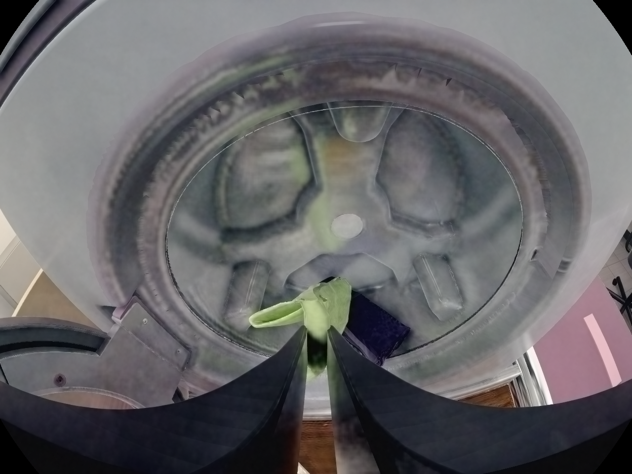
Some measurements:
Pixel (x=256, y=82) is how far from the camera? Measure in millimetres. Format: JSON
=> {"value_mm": 64}
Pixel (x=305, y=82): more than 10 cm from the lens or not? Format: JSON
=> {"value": false}
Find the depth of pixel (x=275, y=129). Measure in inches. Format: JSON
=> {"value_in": 7}
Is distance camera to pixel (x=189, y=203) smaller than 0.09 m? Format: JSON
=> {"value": false}
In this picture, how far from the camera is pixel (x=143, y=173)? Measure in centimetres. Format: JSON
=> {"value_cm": 7}
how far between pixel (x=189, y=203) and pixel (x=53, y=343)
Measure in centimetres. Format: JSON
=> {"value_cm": 12}
